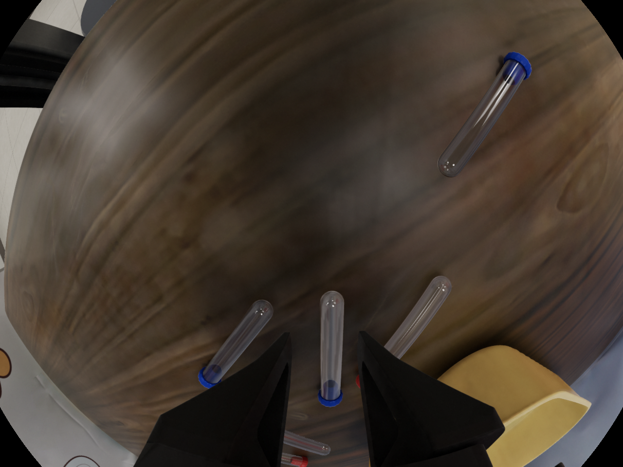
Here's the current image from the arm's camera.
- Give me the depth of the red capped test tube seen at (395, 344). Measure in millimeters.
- Approximately 114 millimeters
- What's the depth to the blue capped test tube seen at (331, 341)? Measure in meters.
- Approximately 0.112 meters
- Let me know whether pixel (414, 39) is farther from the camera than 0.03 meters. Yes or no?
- Yes
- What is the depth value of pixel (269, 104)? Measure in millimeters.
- Approximately 93 millimeters
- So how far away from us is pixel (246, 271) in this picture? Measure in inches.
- Approximately 4.5 inches
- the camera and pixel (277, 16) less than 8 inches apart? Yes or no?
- Yes
